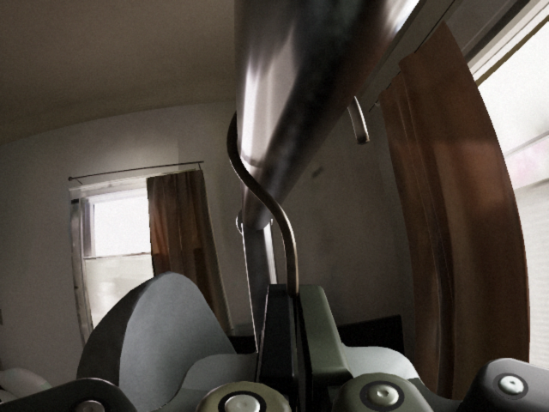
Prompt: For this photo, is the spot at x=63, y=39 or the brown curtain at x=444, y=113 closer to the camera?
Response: The brown curtain at x=444, y=113

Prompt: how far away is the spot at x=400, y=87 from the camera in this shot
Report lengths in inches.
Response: 43.2 inches

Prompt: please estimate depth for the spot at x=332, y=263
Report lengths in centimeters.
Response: 170.9 centimeters

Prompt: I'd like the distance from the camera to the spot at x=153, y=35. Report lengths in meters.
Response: 1.304 meters

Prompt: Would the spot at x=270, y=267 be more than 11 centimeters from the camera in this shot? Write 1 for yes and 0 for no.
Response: 1

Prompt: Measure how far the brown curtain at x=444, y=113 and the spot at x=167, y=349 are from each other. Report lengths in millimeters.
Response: 1112 millimeters

